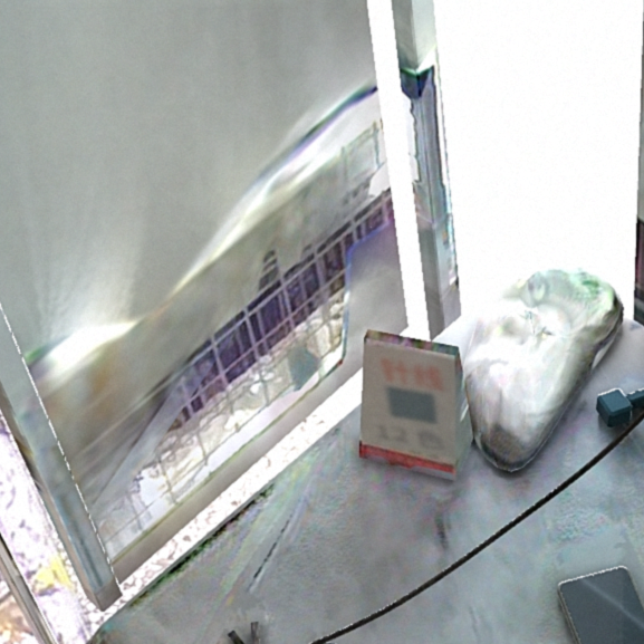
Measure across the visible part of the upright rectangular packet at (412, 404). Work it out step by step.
True span: about 11.3 cm
Opposite edges: (361, 403), (468, 407)
Span in the image = sqrt((468 - 361)^2 + (407 - 403)^2) = 107 px
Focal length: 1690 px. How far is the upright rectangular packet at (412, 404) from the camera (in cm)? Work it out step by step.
Distance = focal length * true span / span in the image = 1690 * 11.3 / 107 = 178.5 cm
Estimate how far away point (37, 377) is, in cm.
161.2
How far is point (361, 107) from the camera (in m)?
1.739
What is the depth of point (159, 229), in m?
1.620
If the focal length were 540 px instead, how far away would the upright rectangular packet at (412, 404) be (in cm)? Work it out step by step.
Distance = focal length * true span / span in the image = 540 * 11.3 / 107 = 57.0 cm
